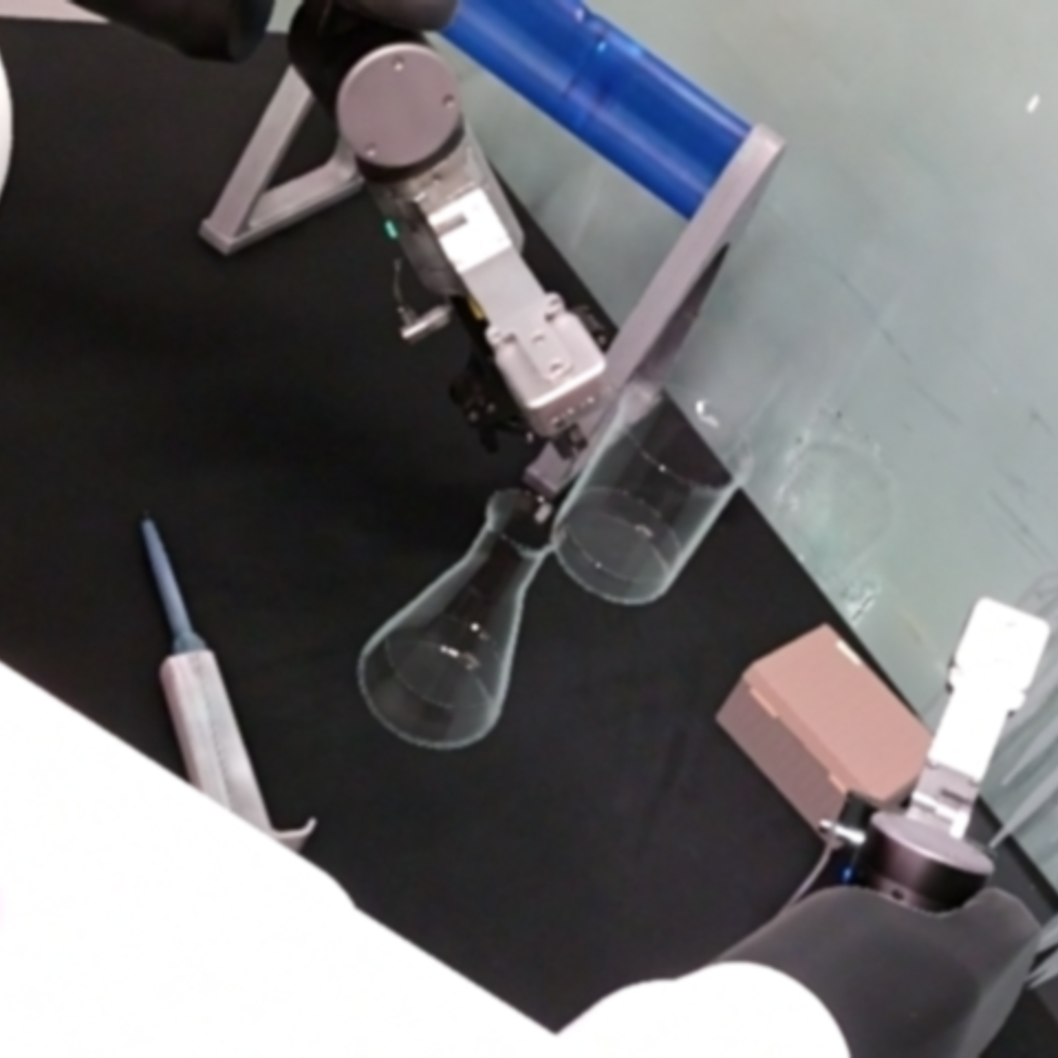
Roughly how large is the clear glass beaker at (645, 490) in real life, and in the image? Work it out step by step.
Real size ~ 14.5 cm
Endpoints: (578, 581), (711, 402)
Size in the image = sqrt((711 - 578)**2 + (581 - 402)**2) = 223 px
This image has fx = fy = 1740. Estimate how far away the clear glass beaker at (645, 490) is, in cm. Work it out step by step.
Depth = focal length * real size / size in the image = 1740 * 14.5 / 223 = 113.1 cm
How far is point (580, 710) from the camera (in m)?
1.048
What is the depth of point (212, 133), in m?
1.286
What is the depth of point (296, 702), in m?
0.954
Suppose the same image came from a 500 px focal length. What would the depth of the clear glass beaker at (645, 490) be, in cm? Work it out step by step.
Depth = focal length * real size / size in the image = 500 * 14.5 / 223 = 32.5 cm
